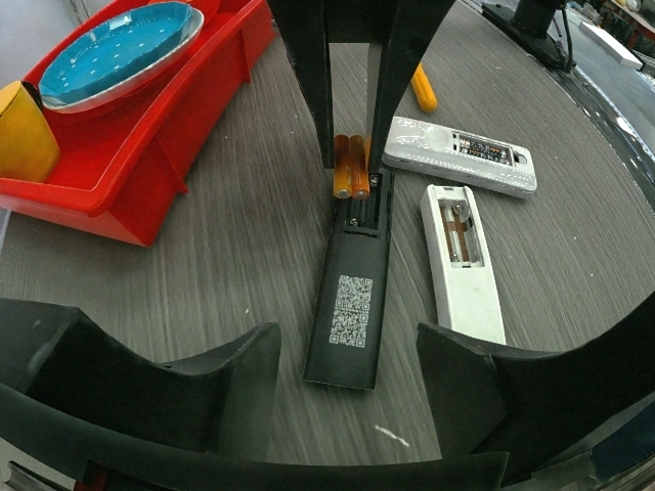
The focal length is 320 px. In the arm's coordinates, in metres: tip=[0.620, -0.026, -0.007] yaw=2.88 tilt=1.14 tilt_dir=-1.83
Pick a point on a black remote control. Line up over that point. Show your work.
Black remote control: pixel (346, 269)
Going straight down, the gripper lands at: (344, 335)
Error right in the image ≈ 0.002 m
Error up in the image ≈ 0.040 m
Image right, in the arm's axes = (cos(yaw), sin(yaw)) = (cos(2.88), sin(2.88)) = (-0.966, 0.259)
Image up, in the arm's axes = (-sin(yaw), cos(yaw)) = (-0.259, -0.966)
Move = error right × image right + error up × image up = 0.002 × (-0.966, 0.259) + 0.040 × (-0.259, -0.966) = (-0.012, -0.038) m
New position = tip + move = (0.620, -0.026) + (-0.012, -0.038) = (0.608, -0.064) m
Length of the move = √((-0.012)² + (-0.038)²) = 0.040 m
Lined up before the move (within 0.02 m)? 0.040 ≥ 0.02, so no
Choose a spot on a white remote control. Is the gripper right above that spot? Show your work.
White remote control: pixel (415, 136)
Going straight down, the gripper lands at: (344, 335)
Error right in the image ≈ 0.058 m
Error up in the image ≈ 0.145 m
Image right, in the arm's axes = (cos(yaw), sin(yaw)) = (cos(2.88), sin(2.88)) = (-0.966, 0.259)
Image up, in the arm's axes = (-sin(yaw), cos(yaw)) = (-0.259, -0.966)
Move = error right × image right + error up × image up = 0.058 × (-0.966, 0.259) + 0.145 × (-0.259, -0.966) = (-0.094, -0.125) m
New position = tip + move = (0.620, -0.026) + (-0.094, -0.125) = (0.526, -0.151) m
Length of the move = √((-0.094)² + (-0.125)²) = 0.156 m
Lined up (within 0.02 m)? 0.156 ≥ 0.02, so no
